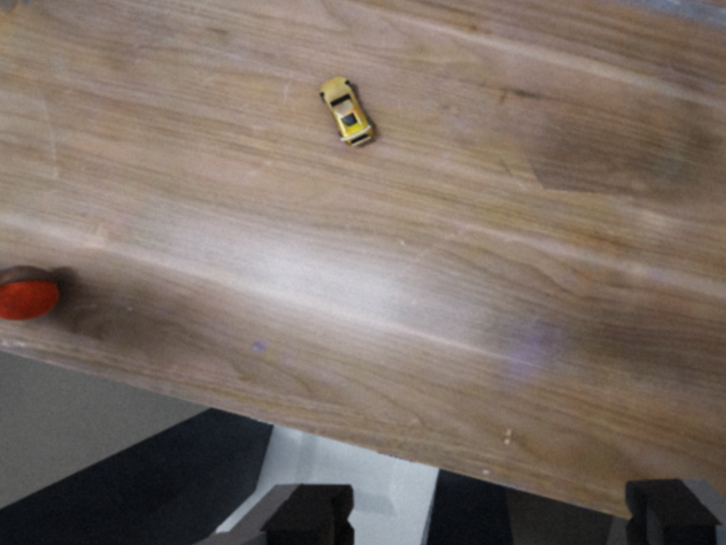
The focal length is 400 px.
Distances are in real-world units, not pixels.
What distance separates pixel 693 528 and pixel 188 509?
79.0cm

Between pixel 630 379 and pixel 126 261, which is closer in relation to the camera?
pixel 630 379

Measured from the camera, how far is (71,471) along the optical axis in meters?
1.500

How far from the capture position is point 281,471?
36.85 inches

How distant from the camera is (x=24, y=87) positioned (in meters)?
0.475

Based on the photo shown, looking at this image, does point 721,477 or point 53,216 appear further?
point 53,216

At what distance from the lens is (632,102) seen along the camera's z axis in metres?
0.308

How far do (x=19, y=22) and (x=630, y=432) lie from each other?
2.231 ft

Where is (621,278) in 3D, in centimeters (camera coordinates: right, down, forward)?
(24.1, 0.6, 30.8)

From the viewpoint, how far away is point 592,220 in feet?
1.042

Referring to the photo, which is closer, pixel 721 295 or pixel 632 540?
pixel 632 540

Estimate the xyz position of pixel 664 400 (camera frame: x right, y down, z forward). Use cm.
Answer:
(27.5, 11.8, 29.5)

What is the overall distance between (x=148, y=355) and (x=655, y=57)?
543 mm

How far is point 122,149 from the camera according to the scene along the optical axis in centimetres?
44.7

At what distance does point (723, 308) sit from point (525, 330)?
0.186 meters

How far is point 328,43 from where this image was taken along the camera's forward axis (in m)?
0.395

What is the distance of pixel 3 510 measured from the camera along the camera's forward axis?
626 millimetres

